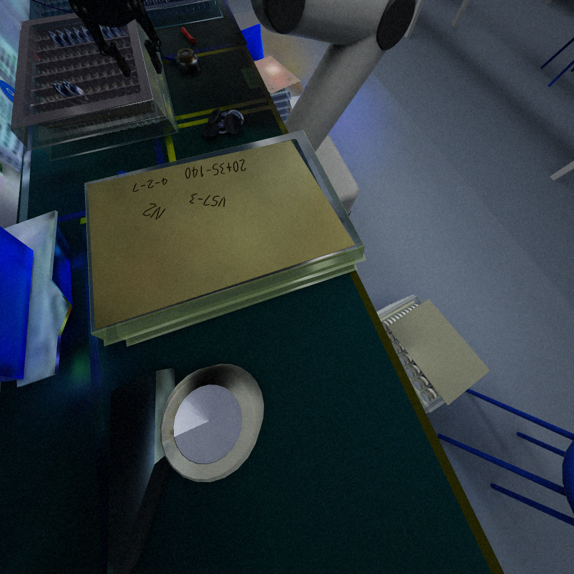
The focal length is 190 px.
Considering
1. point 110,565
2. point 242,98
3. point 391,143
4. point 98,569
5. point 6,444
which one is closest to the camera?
point 110,565

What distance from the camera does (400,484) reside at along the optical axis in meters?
0.264

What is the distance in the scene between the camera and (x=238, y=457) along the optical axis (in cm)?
23.0

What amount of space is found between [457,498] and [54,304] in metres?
0.616

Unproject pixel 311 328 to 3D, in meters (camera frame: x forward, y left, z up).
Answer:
(0.326, -0.041, -0.069)

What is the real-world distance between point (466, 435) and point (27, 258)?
1.569m

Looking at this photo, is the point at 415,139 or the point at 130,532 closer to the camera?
the point at 130,532

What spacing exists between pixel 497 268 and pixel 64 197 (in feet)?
6.262

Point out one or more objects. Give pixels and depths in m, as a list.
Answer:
- tan cardboard cover [157,242]: 0.279 m
- white slab [50,328]: 0.266 m

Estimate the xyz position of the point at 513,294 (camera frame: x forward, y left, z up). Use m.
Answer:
(1.132, -1.318, -0.041)

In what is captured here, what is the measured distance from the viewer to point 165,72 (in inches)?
21.11

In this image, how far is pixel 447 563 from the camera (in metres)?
0.240

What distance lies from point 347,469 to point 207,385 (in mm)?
224

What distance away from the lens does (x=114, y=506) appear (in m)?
0.219

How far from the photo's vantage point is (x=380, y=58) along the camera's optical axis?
64.3 cm

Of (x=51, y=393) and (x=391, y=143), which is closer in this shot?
(x=51, y=393)

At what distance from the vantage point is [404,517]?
25.3 centimetres

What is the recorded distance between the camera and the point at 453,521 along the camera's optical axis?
25.2 centimetres
